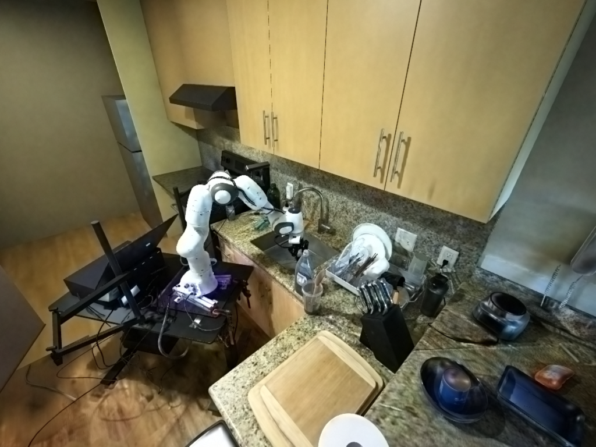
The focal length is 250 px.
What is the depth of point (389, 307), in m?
1.028
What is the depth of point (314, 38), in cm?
111.8
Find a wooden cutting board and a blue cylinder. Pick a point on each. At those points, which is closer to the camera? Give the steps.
Wooden cutting board: at (263, 421), depth ~ 84.5 cm
Blue cylinder: at (450, 390), depth ~ 74.5 cm
Depths: 74.5 < 84.5
Answer: blue cylinder
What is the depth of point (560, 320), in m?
1.050
